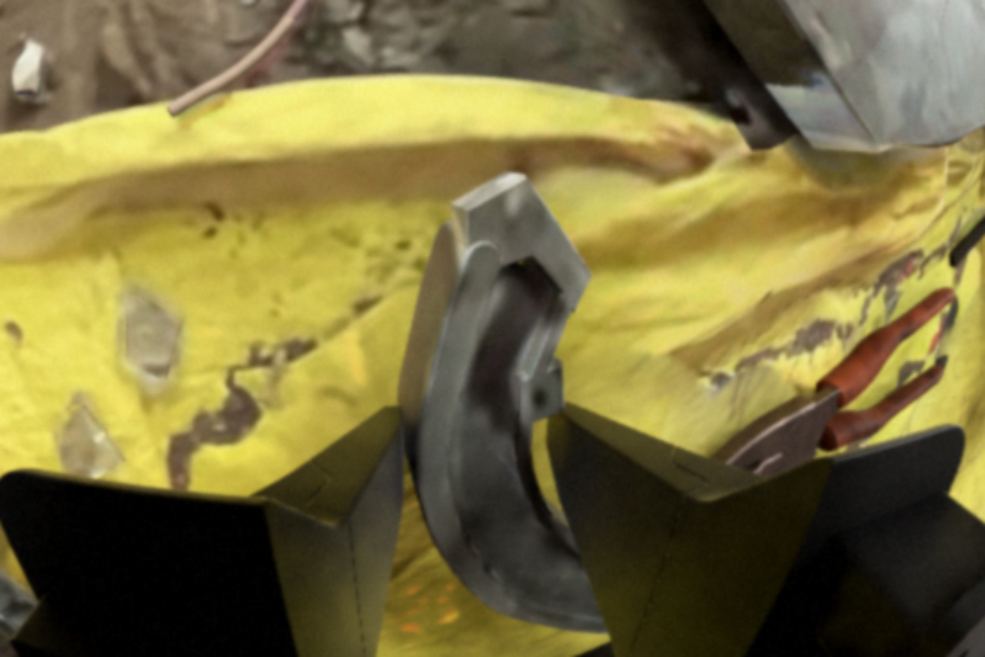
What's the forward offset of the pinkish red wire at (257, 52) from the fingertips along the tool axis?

1.9 cm

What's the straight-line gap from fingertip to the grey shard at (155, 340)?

8.5 cm

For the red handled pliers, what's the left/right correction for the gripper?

right by 11.5 cm

